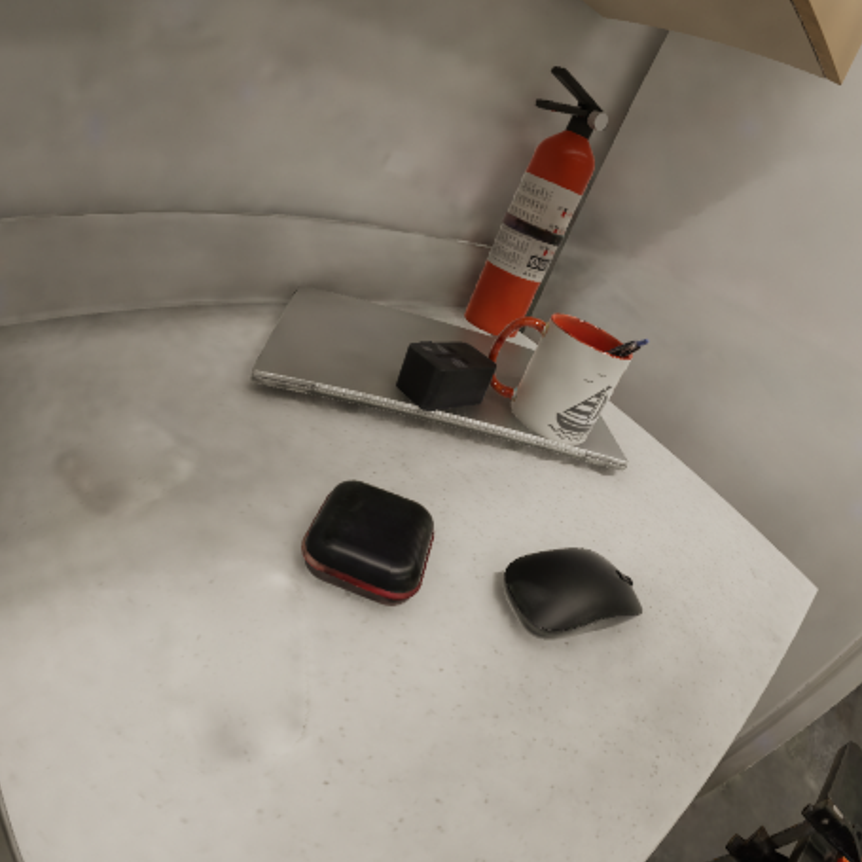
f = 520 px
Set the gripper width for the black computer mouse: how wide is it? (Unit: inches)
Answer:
about 2.4 inches
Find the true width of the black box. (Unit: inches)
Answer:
about 3.2 inches
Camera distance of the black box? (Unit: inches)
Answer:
about 16.7 inches
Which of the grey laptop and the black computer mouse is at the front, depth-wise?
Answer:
the black computer mouse
